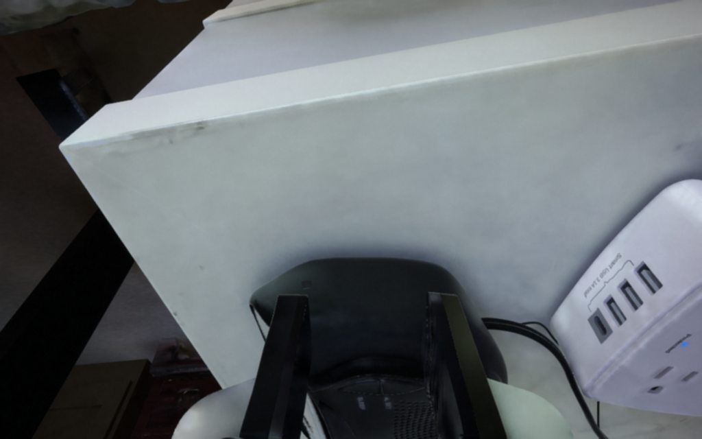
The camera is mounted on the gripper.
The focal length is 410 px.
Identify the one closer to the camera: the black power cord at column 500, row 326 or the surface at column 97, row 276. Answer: the black power cord at column 500, row 326
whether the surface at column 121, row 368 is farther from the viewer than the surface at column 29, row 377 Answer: yes
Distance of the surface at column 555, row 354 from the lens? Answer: 7.3 inches
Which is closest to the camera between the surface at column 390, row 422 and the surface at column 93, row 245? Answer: the surface at column 390, row 422
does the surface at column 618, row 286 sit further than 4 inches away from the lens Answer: yes
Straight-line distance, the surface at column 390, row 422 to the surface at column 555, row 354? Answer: 3.2 inches
